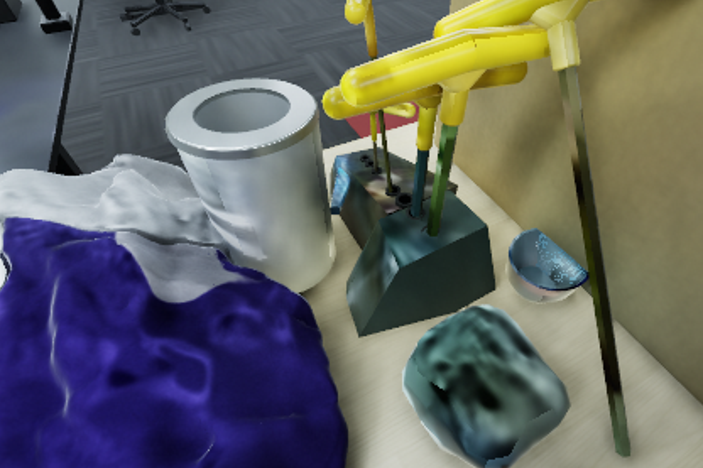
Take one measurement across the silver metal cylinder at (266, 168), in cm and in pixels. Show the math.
Real size ≈ 17.1 cm
Opposite edges: (223, 82), (321, 278)
Size in pixels = √((321 - 223)² + (278 - 82)²) = 219 px
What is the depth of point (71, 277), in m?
0.205
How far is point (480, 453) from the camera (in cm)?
20.3
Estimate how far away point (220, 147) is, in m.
0.215
